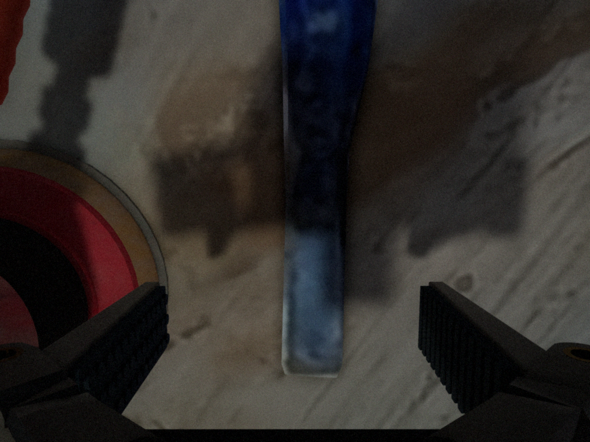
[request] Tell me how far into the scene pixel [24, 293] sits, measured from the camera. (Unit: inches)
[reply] Roughly 6.0in from the viewpoint.
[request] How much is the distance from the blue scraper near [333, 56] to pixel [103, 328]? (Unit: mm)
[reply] It's about 118mm.
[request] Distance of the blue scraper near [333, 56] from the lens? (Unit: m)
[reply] I'd estimate 0.162m.
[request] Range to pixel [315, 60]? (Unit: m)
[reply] 0.163m or so.
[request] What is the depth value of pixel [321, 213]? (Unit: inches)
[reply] Maybe 7.2in.
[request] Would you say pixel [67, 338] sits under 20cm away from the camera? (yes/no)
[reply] yes
